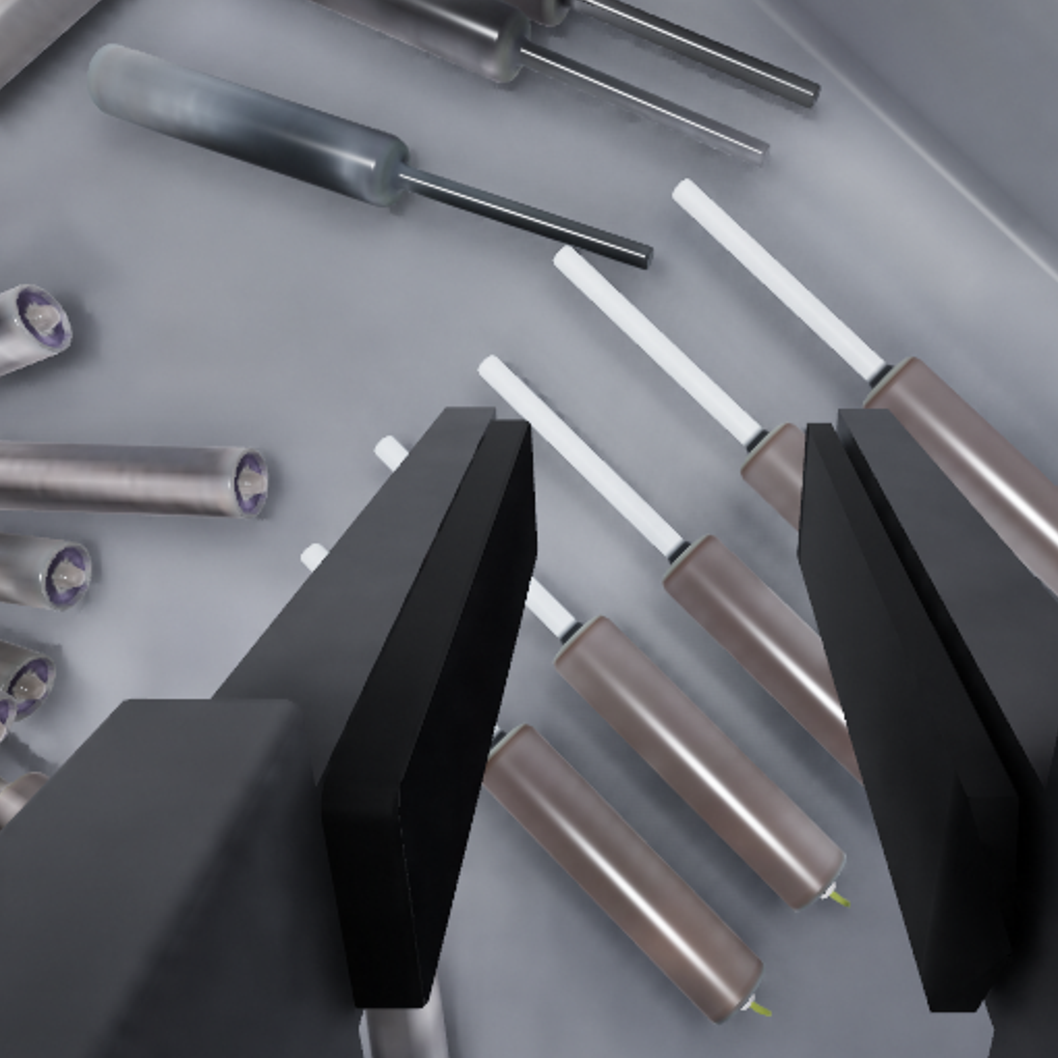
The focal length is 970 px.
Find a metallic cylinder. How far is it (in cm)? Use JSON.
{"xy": [189, 94], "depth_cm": 14.1}
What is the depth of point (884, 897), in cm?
13.8
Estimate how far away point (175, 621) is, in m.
0.150
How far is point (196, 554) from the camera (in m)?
0.150
